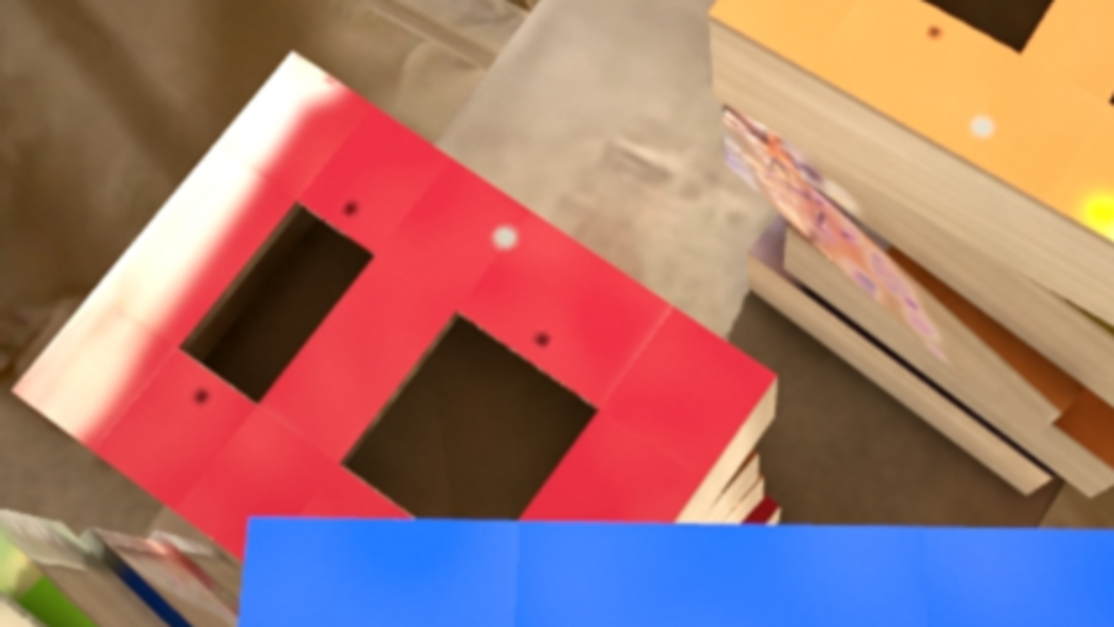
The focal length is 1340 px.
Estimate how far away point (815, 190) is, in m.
0.325
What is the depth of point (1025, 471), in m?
0.397
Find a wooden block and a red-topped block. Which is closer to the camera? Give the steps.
Wooden block: pixel (976, 335), depth ≈ 31.6 cm
Red-topped block: pixel (231, 335), depth ≈ 27.6 cm
Depths: 27.6 < 31.6
Closer to the camera: red-topped block
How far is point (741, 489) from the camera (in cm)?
29.4
